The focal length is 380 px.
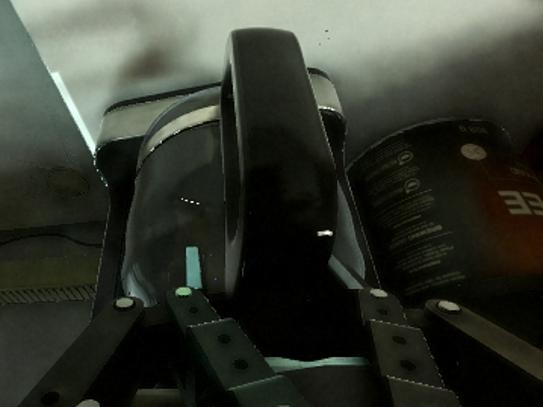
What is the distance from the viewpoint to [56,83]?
274 mm

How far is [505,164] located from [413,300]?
0.136 m

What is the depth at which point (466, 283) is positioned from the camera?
285 mm

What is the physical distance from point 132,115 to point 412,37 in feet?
0.697

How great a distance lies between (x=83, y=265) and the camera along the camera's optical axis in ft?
1.768

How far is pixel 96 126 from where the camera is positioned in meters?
0.313

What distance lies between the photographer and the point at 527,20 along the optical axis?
1.028 ft

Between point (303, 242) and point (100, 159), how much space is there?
0.220 m

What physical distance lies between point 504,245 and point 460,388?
0.204m

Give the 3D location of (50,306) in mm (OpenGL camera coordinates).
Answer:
(-378, -173, -551)

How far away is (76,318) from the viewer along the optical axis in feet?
1.776

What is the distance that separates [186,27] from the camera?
0.263 meters

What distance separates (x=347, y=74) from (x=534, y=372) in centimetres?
25.8

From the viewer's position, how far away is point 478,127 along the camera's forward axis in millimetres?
373

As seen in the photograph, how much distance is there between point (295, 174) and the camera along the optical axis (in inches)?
4.99

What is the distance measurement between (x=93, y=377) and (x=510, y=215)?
310 millimetres

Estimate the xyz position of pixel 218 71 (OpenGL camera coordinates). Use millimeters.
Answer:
(-49, 103, -296)

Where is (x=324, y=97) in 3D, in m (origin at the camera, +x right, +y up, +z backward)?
(0.028, 0.075, -0.286)
